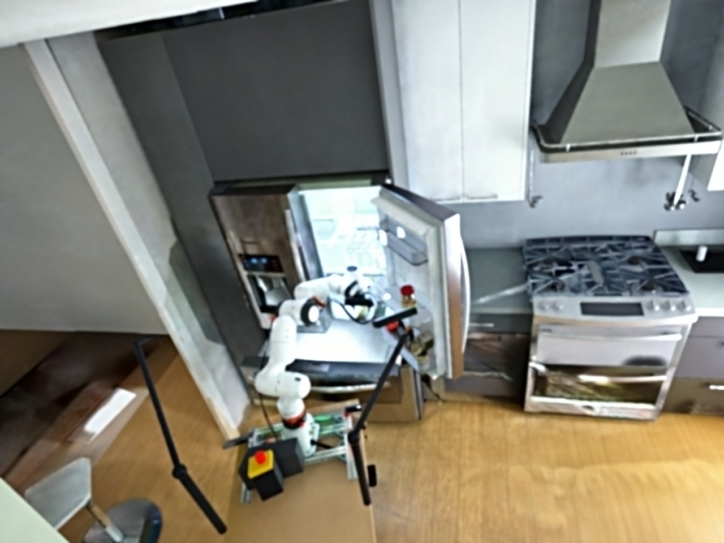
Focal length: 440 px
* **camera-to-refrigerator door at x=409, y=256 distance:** 1.80 m
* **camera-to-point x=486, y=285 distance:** 2.63 m
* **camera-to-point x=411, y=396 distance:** 2.78 m
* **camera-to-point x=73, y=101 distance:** 1.85 m
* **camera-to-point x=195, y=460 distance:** 2.97 m
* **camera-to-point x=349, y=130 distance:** 1.94 m
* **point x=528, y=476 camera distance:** 2.54 m
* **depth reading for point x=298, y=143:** 2.02 m
